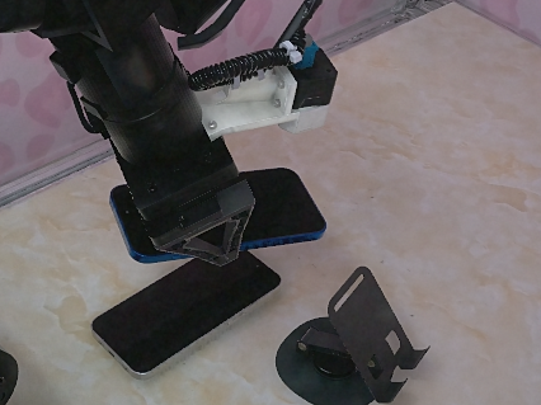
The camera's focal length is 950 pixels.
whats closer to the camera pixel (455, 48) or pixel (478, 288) Pretty sure it's pixel (478, 288).
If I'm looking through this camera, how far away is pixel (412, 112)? The depth is 95.6 centimetres.
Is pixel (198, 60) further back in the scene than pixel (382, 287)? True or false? true
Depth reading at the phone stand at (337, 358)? That's 71.1 centimetres.
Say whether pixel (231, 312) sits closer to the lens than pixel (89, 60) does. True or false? false
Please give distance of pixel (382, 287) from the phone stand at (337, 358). It's about 9.2 centimetres.
